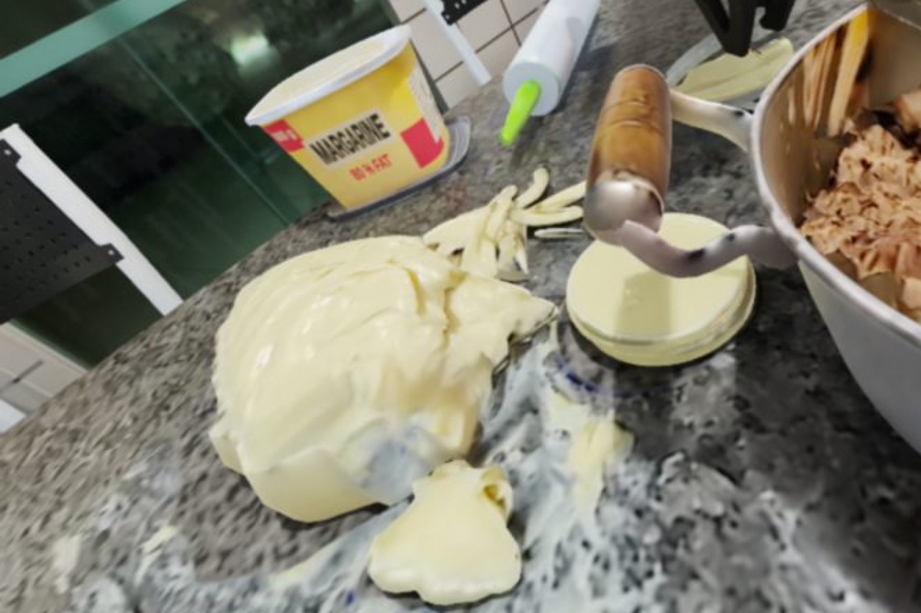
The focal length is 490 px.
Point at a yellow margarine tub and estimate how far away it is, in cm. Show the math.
Pixel: (384, 106)
Endpoints: (291, 155), (431, 92)
Size in the image = sqrt((431 - 291)^2 + (155 - 92)^2) = 154 px
True size ≈ 12.0 cm
Distance from the camera = focal length * true size / size in the image = 490 * 12.0 / 154 = 38.2 cm
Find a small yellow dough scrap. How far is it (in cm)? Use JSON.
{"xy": [461, 563], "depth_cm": 15.3}
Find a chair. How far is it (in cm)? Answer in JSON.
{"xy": [103, 255], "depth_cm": 66.8}
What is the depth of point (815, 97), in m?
0.16
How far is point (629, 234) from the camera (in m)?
0.11
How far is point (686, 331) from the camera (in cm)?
17.7
